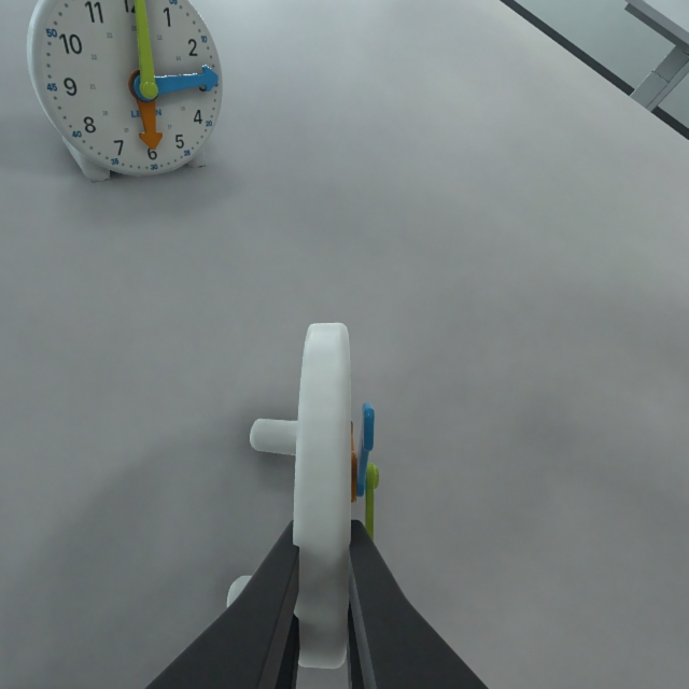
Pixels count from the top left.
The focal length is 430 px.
more remote of the white teaching clock at (322, 440) and the spot at pixel (684, 146) - the spot at pixel (684, 146)
camera-to-spot at pixel (108, 563) distance - 14.7 centimetres
the spot at pixel (566, 69) farther than the spot at pixel (453, 546) by - 48.7 centimetres
the spot at pixel (82, 587)-to-spot at pixel (70, 373) depth gap - 3.5 centimetres
Euclidean the spot at pixel (566, 69)–the white teaching clock at (322, 440) - 82.2 centimetres
